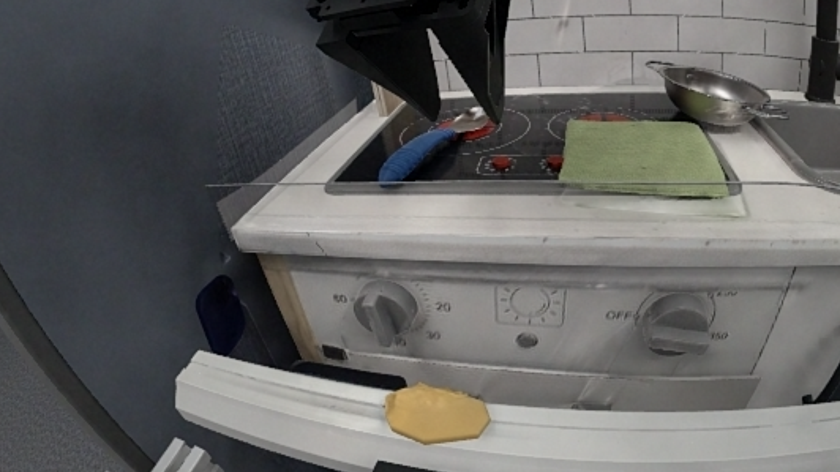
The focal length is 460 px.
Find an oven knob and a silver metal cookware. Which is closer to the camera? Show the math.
Oven knob: at (375, 314), depth ≈ 27.2 cm
Silver metal cookware: at (723, 92), depth ≈ 32.9 cm
Compare the depths: 27.2 < 32.9
Closer to the camera: oven knob
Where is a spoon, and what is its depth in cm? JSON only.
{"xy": [466, 120], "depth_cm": 37.3}
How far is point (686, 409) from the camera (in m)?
0.267
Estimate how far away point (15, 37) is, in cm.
19.3
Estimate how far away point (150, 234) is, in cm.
31.6
